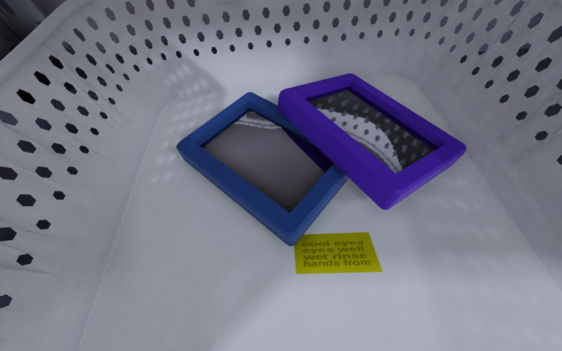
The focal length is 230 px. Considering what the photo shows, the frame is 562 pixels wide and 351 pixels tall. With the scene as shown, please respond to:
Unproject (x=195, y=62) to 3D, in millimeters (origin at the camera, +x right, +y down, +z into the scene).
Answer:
(-70, -92, 187)

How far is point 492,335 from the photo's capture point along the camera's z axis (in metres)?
0.096

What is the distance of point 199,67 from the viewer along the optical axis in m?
0.190

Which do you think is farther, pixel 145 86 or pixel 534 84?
pixel 145 86

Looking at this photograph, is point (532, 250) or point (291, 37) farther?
point (291, 37)

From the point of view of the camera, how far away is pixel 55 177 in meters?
0.116

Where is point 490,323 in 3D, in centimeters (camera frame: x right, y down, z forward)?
(9.0, 6.3, 9.8)

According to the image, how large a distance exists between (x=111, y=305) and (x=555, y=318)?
200mm

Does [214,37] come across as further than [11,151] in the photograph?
Yes

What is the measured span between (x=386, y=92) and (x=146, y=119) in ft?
0.629

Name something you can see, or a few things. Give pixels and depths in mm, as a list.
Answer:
- dark blue mirror (259, 150): 147 mm
- purple mirror (359, 138): 134 mm

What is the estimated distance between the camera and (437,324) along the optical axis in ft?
0.325

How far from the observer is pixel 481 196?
0.131 m

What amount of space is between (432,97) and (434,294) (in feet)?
0.467

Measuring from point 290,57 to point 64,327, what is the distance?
0.709 feet

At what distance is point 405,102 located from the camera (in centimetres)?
17.9

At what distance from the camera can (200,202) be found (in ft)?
0.460

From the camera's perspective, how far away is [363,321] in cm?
10.1
